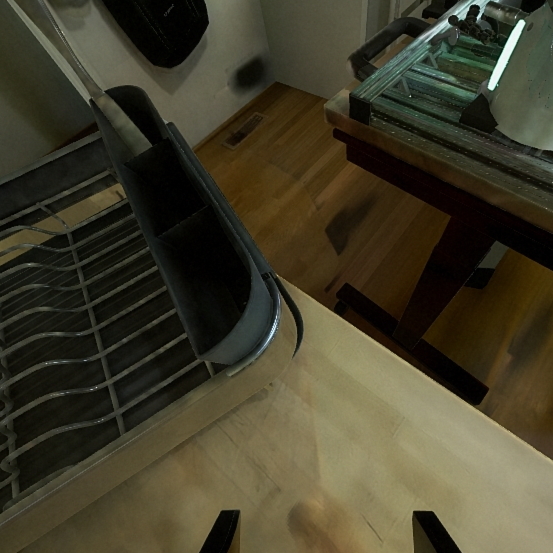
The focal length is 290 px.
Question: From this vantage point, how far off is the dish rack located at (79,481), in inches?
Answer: 7.1 in

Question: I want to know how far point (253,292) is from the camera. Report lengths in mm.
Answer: 165 mm

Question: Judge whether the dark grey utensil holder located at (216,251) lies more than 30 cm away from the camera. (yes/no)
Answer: no

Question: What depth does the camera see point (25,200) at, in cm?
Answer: 36.8 cm

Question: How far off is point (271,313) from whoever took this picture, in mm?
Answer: 205 mm

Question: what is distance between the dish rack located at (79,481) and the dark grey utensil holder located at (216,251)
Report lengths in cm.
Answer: 17.5 cm

